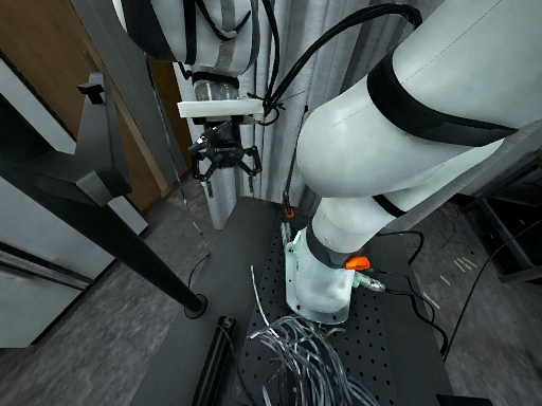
What's the z-distance of pixel (x=227, y=66) from the camera? (in cm) Return JSON.

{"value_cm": 26.2}

Based on this photo, what's the distance between pixel (x=396, y=120) and pixel (x=66, y=189)? (in cm) Return JSON.

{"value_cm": 21.3}

Give me the direct distance from pixel (x=133, y=120) to pixel (x=177, y=241). (in cm) Return JSON.

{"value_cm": 100.0}

What's the camera depth reading for pixel (x=177, y=241)? (in cm) Return JSON.

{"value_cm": 144.6}

Which one's nearer, pixel (x=133, y=120) or pixel (x=66, y=189)? Return JSON.

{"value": "pixel (x=66, y=189)"}

Tell me the distance between the camera and pixel (x=396, y=120). (in cm) Return JSON.

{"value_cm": 11.8}

Pixel (x=410, y=111) and pixel (x=44, y=276): which is further from the camera? Return JSON.

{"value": "pixel (x=44, y=276)"}

In three-dimensional space, how far apart are pixel (x=410, y=111) and pixel (x=44, y=276)? (in cm) Return JSON.

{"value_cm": 156.6}

